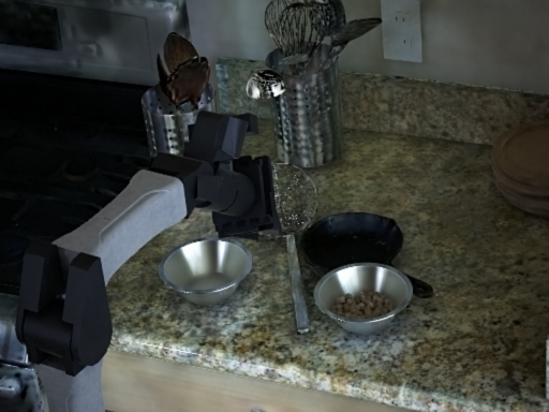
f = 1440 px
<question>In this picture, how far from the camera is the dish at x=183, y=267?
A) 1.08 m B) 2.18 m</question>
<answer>B</answer>
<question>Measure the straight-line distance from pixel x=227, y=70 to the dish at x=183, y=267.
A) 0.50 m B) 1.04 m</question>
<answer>A</answer>
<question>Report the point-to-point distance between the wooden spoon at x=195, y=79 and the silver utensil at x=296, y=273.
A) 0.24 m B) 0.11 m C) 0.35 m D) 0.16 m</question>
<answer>C</answer>
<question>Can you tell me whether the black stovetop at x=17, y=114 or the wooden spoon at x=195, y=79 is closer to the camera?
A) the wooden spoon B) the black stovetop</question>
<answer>A</answer>
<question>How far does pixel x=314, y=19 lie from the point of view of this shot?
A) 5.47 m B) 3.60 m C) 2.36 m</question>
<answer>C</answer>
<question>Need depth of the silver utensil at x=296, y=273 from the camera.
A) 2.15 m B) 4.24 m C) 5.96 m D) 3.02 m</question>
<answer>A</answer>
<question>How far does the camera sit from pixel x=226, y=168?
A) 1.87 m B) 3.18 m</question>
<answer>A</answer>
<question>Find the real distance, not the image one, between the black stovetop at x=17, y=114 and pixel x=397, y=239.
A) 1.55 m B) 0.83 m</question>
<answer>B</answer>
